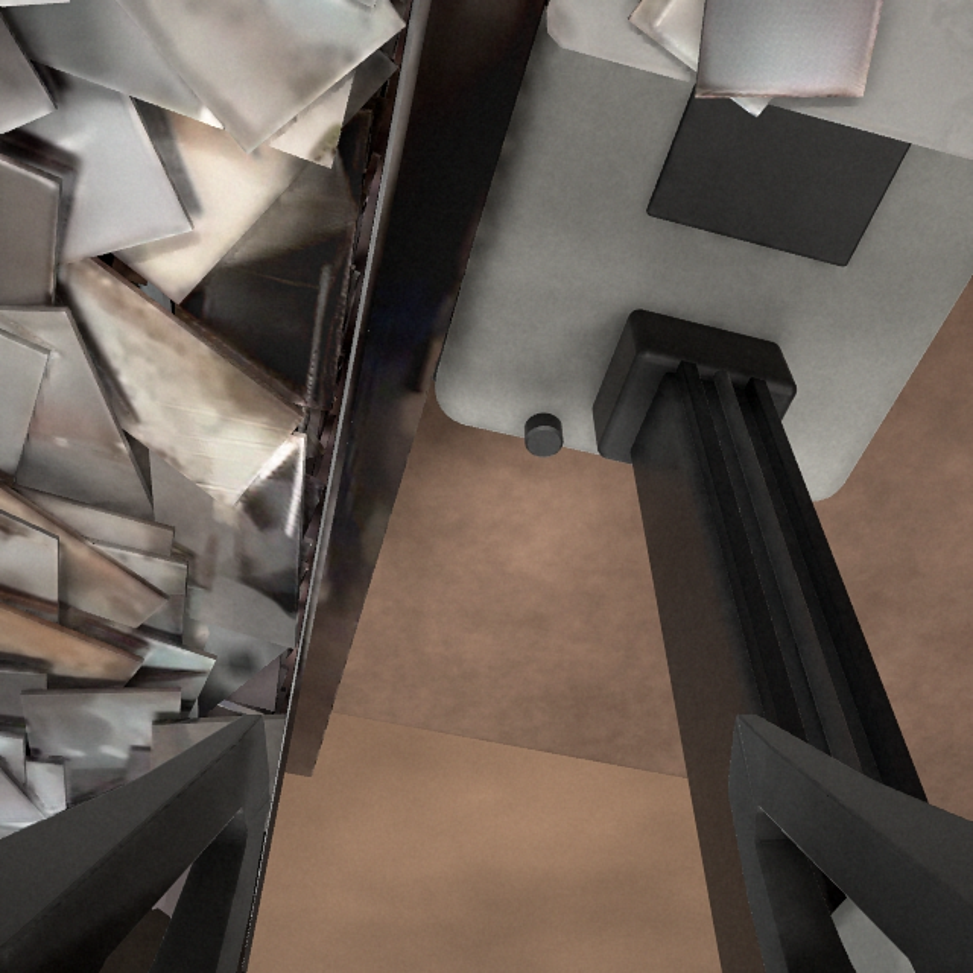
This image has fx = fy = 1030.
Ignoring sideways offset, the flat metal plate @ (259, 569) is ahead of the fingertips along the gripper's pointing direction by 10 inches.
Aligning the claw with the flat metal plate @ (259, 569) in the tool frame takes 4 inches left and 4 inches down.
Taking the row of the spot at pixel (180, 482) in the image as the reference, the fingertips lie below it.
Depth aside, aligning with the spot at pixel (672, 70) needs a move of 3 inches right and 4 inches up.
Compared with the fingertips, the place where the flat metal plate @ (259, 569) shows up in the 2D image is higher.
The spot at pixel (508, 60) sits 13 inches from the gripper's fingertips.
